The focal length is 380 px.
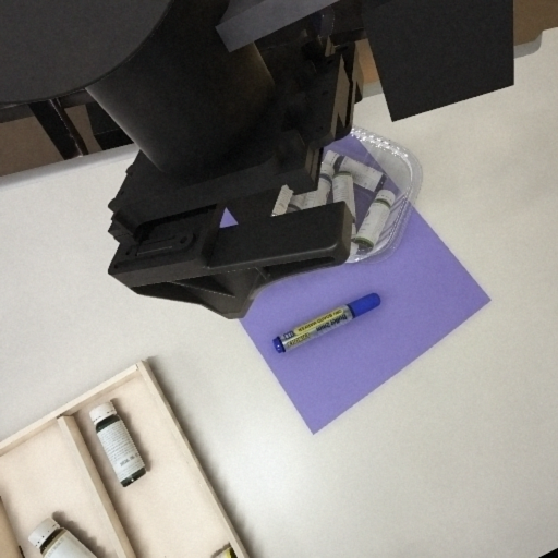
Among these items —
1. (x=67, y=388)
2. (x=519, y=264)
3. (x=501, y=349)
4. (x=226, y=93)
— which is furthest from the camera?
(x=519, y=264)

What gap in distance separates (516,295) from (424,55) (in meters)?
0.462

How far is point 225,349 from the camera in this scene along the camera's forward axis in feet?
1.377

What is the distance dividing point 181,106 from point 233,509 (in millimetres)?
379

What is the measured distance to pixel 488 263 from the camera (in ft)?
1.539

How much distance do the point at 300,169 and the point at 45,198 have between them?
44.7cm

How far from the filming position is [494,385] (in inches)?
16.79

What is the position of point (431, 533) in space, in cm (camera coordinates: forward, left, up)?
(38.0, -15.0, -25.2)

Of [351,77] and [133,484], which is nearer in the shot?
[351,77]

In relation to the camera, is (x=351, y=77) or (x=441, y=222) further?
(x=441, y=222)

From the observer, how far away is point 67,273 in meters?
0.434

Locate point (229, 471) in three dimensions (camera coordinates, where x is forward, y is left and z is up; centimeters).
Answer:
(38.5, 5.0, -19.3)

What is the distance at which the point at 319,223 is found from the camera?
12.7 centimetres

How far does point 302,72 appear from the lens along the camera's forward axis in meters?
0.141

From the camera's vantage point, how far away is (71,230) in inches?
17.65

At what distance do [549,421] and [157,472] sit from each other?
41.9 cm

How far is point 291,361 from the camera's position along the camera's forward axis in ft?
1.373

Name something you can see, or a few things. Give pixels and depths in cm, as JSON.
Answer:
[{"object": "marker", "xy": [286, 341], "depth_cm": 40.4}, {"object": "white vial", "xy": [113, 443], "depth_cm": 36.2}]
